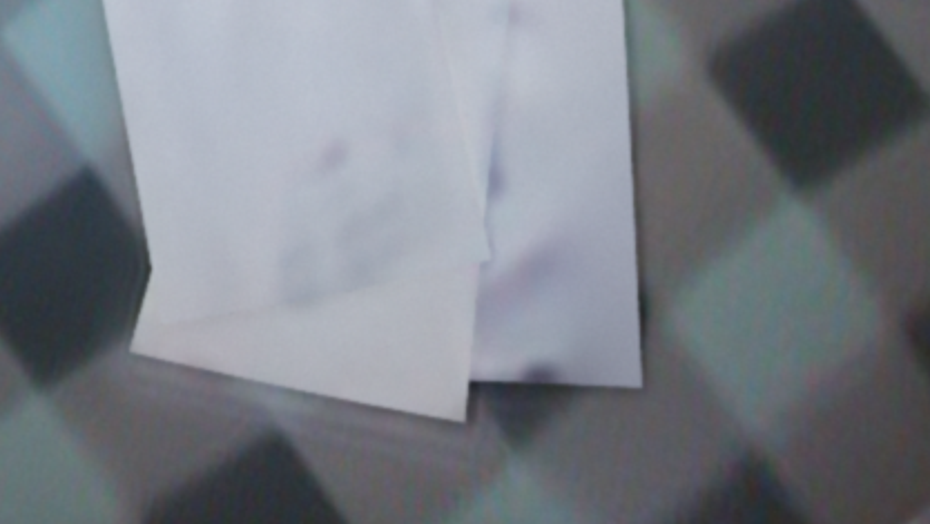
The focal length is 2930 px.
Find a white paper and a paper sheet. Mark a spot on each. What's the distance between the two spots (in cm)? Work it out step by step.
White paper: at (551, 183), depth ≈ 179.7 cm
Paper sheet: at (373, 348), depth ≈ 180.1 cm
Offset across the image ≈ 14.9 cm
Depth offset = 180.1 - 179.7 = 0.4 cm
Straight-line distance = √(offset across the image² + depth offset²) = √(14.9² + 0.4²) = 14.9 cm
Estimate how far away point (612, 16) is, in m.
1.81
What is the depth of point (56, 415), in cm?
179.6
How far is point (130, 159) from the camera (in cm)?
184.0
